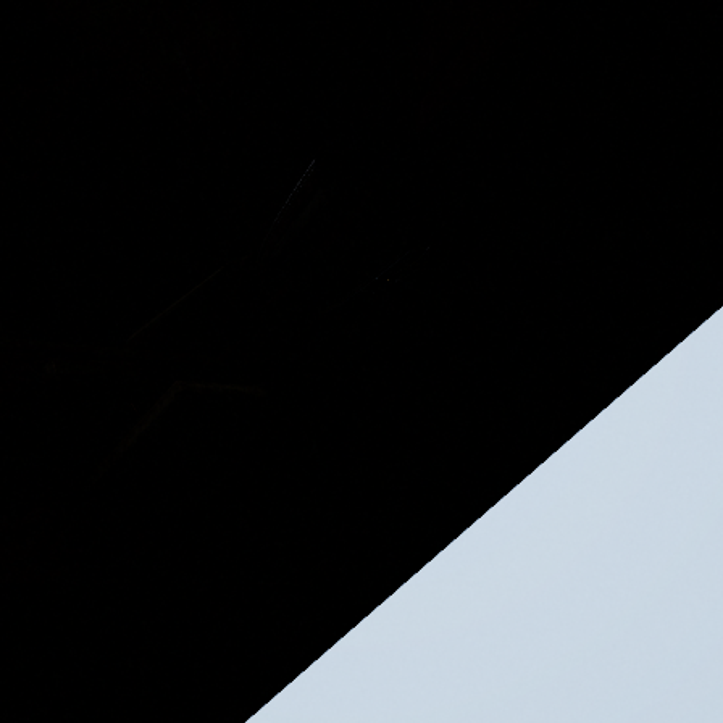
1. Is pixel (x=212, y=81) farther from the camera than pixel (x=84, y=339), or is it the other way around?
pixel (x=212, y=81)
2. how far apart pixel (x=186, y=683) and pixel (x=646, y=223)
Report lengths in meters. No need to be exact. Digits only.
0.6
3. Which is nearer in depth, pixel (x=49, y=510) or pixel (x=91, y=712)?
pixel (x=49, y=510)
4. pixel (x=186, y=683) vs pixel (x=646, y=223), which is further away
pixel (x=186, y=683)
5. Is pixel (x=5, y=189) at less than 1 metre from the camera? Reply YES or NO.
NO
